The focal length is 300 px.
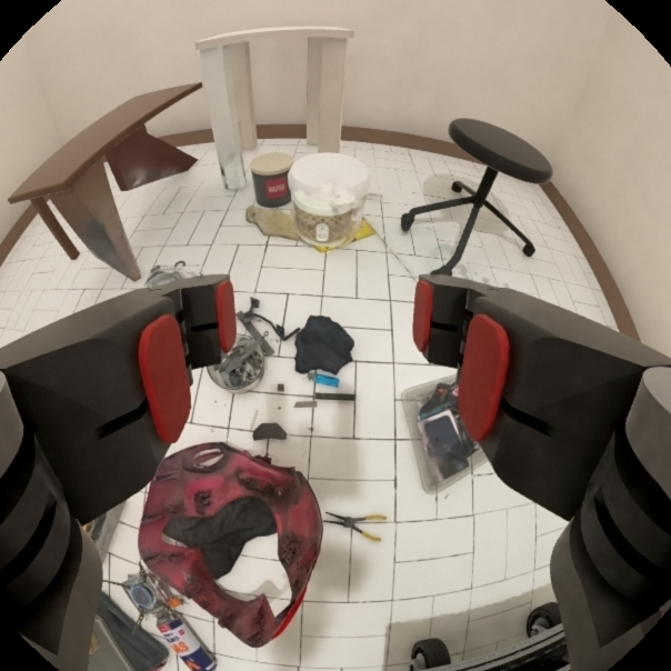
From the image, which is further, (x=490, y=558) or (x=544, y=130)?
(x=544, y=130)

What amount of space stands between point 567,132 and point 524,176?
1.14 meters

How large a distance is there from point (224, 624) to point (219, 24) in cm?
207.1

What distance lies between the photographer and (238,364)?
28.83 inches

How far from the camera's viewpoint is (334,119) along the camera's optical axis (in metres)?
0.95

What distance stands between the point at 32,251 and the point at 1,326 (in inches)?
18.16

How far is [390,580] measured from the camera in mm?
499

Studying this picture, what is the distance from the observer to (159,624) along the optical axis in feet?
1.13

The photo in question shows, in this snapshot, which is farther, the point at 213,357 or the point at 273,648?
the point at 273,648

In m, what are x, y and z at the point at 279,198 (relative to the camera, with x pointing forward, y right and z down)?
(1.017, -0.208, -0.512)

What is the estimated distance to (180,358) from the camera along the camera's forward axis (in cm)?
8.3

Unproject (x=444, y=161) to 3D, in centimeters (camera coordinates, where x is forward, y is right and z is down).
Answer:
(136.5, 60.0, -95.2)

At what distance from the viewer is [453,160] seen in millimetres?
1389

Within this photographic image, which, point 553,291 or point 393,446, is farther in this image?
point 553,291

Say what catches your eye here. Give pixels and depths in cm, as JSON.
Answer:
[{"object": "red plastic fairing", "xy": [223, 478], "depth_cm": 57.2}, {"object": "seat", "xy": [498, 143], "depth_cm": 68.3}, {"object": "white table", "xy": [326, 104], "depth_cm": 90.0}, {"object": "round white-lidded container", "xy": [336, 211], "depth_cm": 78.9}, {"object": "camping gas burner", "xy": [142, 584], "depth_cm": 39.2}, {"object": "brown table", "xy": [73, 189], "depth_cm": 53.0}]

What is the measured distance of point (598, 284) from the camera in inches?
39.92

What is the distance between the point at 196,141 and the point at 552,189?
83.33 inches

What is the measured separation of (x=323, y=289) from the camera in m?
0.87
